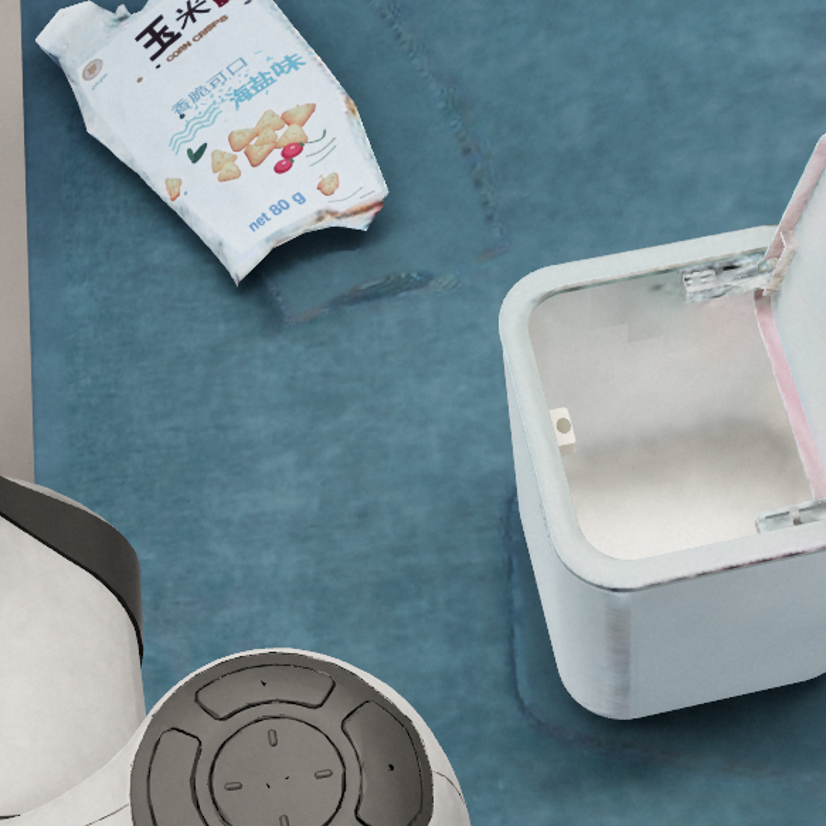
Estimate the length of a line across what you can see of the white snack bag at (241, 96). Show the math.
Physical size ~ 10.9 cm
Opposite edges: (141, 178), (307, 43)
Size in pixels = sqrt((307 - 141)**2 + (178 - 43)**2) = 214 px
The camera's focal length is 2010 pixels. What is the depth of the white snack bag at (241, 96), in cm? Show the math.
Depth = focal length * physical size / size in pixels = 2010 * 10.9 / 214 = 102.4 cm
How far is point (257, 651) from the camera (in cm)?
49.5
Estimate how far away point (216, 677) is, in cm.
48.7
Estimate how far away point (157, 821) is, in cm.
46.6
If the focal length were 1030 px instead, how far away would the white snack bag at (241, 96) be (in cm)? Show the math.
Depth = focal length * physical size / size in pixels = 1030 * 10.9 / 214 = 52.5 cm
